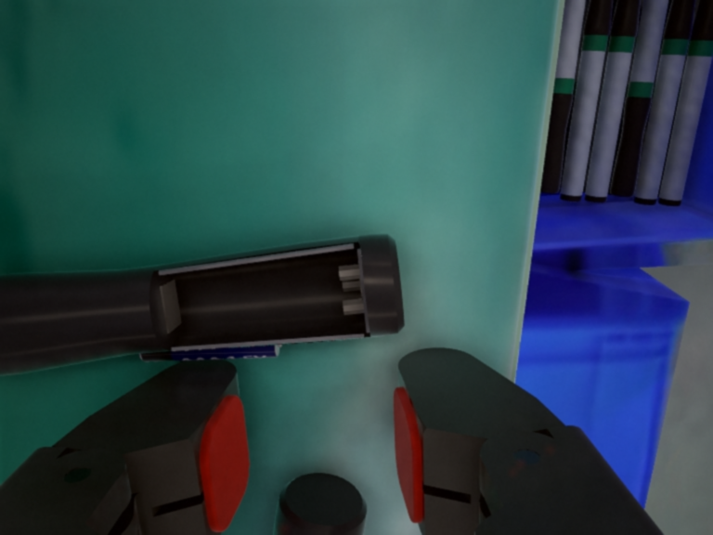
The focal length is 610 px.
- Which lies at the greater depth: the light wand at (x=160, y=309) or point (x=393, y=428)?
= point (x=393, y=428)
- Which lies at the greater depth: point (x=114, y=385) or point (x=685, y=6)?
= point (x=685, y=6)
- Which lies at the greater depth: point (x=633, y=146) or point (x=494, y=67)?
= point (x=633, y=146)
